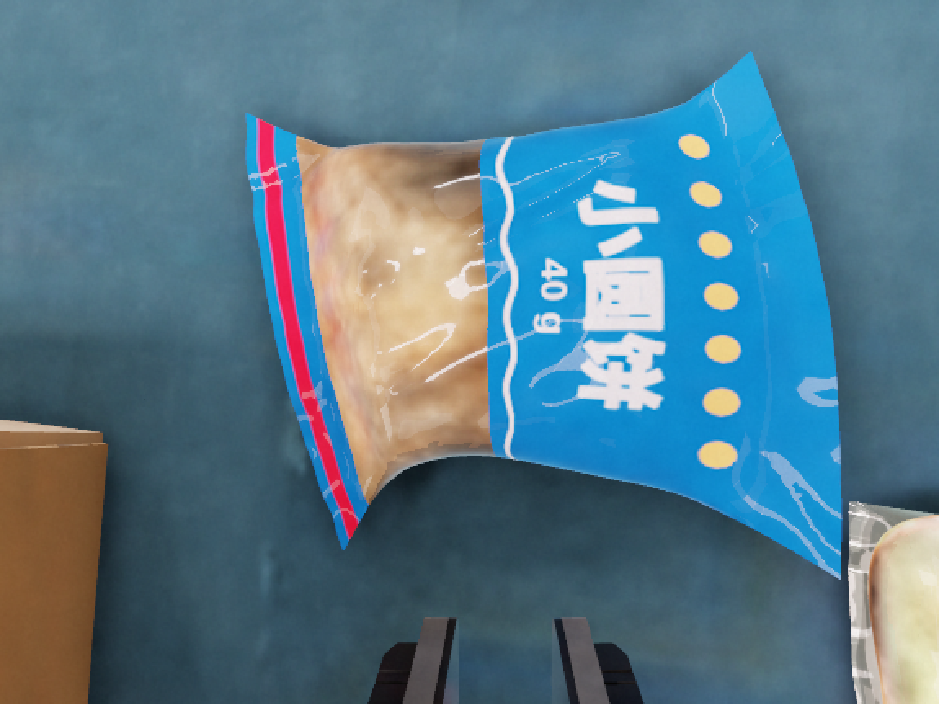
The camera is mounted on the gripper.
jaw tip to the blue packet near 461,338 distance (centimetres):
7
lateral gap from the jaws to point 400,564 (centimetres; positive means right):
-3
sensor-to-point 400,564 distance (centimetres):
24
